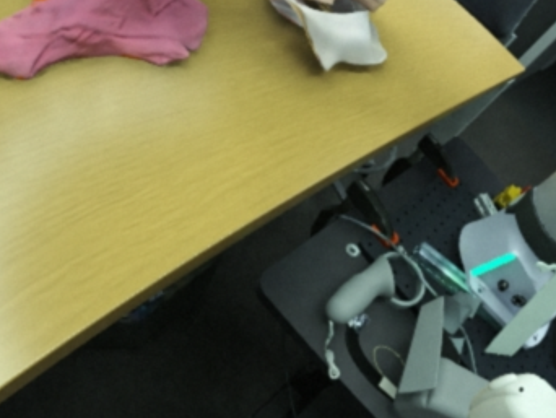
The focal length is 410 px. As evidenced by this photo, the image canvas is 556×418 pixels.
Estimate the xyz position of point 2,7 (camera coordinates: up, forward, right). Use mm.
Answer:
(245, 370, -334)

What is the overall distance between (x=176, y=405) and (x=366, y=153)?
102.5cm

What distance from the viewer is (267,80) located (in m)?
0.440

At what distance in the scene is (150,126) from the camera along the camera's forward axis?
35.2 cm

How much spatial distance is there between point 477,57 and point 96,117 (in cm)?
74.0

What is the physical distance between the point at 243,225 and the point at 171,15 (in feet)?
0.846

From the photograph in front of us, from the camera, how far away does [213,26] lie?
0.463 metres

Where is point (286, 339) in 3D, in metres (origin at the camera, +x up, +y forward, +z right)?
(-0.448, 1.349, 0.026)

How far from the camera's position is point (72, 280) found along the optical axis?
0.259 m

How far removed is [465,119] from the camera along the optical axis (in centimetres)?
96.1

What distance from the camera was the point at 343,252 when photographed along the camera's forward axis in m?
0.527

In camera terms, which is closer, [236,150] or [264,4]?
[236,150]

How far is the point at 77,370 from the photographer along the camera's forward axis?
1059mm

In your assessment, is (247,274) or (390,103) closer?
(390,103)

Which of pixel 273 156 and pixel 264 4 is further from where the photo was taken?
pixel 264 4

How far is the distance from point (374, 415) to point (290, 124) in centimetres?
33.7

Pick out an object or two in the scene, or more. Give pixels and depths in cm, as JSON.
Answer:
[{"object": "pink cloth", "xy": [148, 28], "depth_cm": 38.7}, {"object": "controller", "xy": [343, 308], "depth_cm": 43.4}, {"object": "white bag", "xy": [348, 33], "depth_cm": 47.8}]

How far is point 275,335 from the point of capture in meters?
1.342
